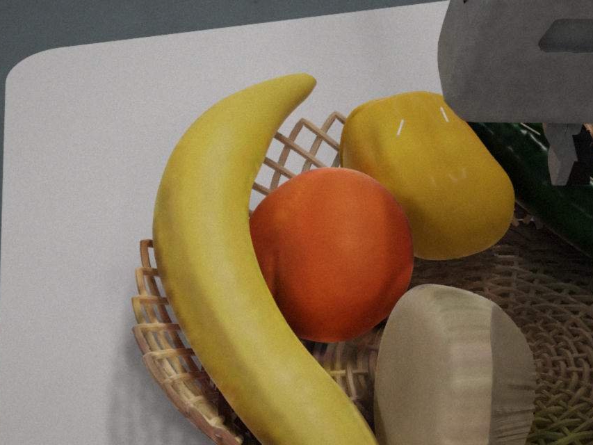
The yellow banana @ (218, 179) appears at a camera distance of 0.525 meters.
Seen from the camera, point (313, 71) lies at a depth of 0.748 meters.
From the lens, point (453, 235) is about 0.558 meters away.
